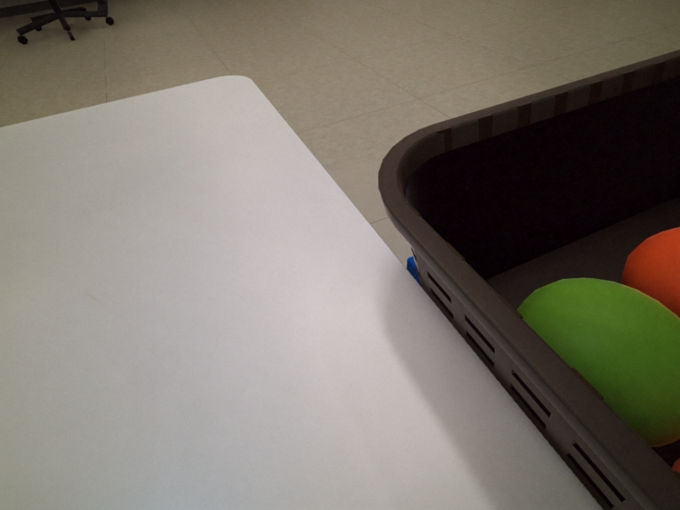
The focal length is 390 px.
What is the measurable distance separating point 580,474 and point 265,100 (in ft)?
1.12

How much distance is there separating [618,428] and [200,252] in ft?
0.62

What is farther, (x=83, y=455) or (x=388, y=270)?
(x=388, y=270)

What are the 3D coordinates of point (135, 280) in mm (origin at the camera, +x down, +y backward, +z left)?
(13, -199, 105)

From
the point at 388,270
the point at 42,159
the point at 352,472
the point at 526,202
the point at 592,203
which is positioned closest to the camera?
the point at 352,472

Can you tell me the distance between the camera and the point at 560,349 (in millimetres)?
151

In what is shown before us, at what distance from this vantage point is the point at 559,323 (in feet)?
0.51

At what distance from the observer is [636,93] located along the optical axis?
219mm

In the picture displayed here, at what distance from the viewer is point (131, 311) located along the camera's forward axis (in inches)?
7.25

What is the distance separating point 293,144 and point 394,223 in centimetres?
16.9

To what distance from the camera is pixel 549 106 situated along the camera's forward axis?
0.656 ft

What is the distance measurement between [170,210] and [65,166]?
12.1 cm

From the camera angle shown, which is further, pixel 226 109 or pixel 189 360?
pixel 226 109

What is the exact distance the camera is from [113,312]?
185 mm

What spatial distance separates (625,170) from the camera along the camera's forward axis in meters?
0.25

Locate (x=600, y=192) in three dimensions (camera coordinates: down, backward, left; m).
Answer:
(-0.040, -0.246, -0.166)

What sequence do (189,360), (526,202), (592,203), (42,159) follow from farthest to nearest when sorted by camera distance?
1. (42,159)
2. (592,203)
3. (526,202)
4. (189,360)

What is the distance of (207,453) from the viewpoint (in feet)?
0.44

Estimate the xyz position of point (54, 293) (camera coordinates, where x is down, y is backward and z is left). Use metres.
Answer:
(0.019, -0.197, 0.146)

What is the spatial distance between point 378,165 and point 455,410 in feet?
3.84

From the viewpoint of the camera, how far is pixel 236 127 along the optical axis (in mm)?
316

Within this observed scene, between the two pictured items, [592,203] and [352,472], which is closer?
[352,472]

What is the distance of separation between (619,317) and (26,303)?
0.877 feet
